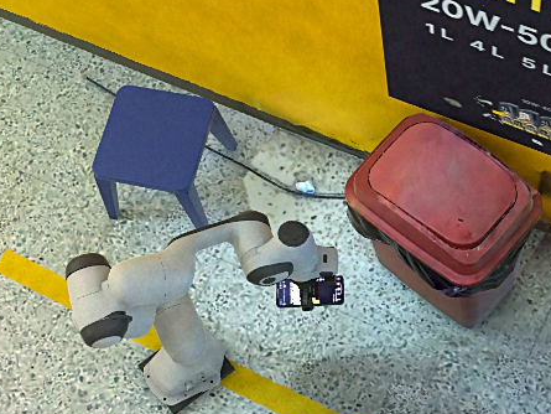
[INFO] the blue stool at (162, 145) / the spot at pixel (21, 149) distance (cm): 59
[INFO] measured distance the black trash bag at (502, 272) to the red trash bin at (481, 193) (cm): 20
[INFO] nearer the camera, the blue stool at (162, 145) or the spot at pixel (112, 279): spot at pixel (112, 279)
